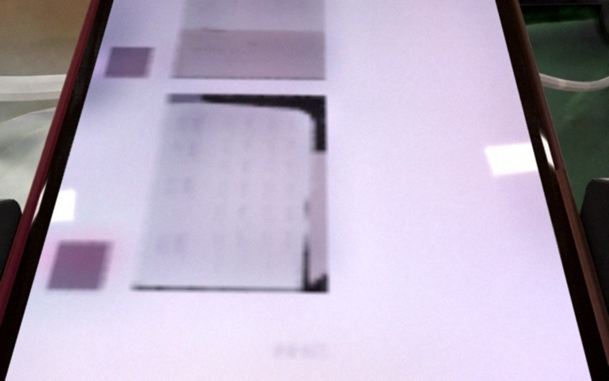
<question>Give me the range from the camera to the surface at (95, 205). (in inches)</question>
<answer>3.2</answer>
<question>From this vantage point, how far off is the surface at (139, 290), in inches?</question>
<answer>3.0</answer>
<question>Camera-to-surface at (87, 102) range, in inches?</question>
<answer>3.6</answer>
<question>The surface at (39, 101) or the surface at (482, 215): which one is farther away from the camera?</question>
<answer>surface at (39, 101)</answer>
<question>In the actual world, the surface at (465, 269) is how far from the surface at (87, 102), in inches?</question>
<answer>2.5</answer>
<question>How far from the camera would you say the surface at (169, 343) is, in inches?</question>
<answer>2.8</answer>
